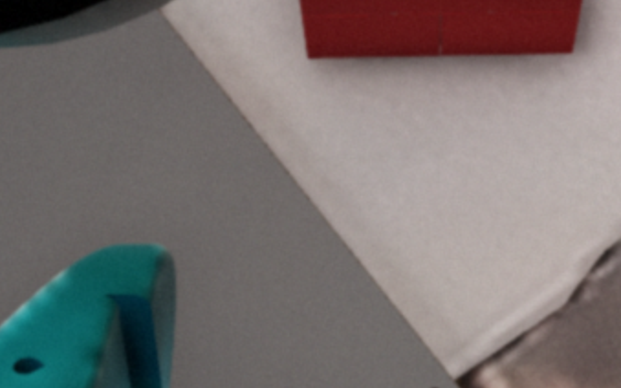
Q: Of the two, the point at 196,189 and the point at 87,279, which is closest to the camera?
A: the point at 87,279
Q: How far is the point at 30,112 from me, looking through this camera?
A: 167 mm
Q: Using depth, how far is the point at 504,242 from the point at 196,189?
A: 35 mm
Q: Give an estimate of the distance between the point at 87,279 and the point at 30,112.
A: 82 mm
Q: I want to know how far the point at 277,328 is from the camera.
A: 153 mm
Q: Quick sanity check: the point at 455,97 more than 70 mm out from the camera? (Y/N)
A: Y
